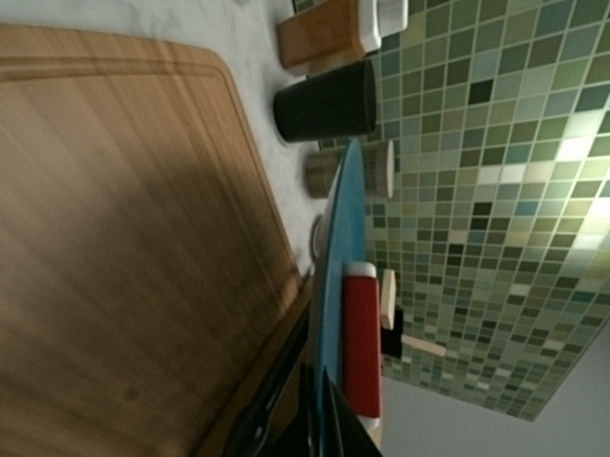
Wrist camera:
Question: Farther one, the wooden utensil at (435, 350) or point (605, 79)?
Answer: the wooden utensil at (435, 350)

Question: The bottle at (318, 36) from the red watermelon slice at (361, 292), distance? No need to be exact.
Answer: 34 cm

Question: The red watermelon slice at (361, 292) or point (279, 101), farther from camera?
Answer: point (279, 101)

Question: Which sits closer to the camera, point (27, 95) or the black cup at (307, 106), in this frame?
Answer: point (27, 95)

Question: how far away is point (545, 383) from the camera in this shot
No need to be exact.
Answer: 61 cm

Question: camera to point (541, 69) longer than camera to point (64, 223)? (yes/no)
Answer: yes

